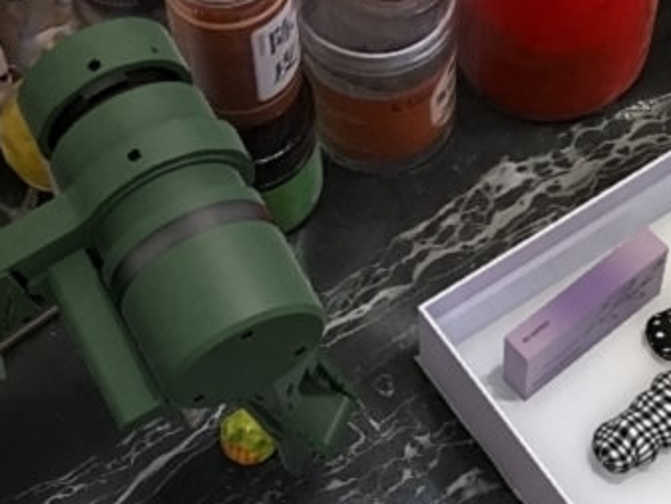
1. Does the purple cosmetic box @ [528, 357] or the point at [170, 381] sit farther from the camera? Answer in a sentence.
The purple cosmetic box @ [528, 357] is deeper.
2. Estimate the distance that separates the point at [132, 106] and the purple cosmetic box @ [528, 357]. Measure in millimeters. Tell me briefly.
374 mm
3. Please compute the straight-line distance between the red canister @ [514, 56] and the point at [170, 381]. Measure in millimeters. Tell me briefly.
Estimated: 465 mm.
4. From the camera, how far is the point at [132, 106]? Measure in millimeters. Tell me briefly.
Estimated at 626 mm.
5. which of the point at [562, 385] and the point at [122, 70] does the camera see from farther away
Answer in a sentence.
The point at [562, 385] is further.
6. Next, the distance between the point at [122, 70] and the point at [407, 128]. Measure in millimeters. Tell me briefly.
Somewhere around 406 mm.
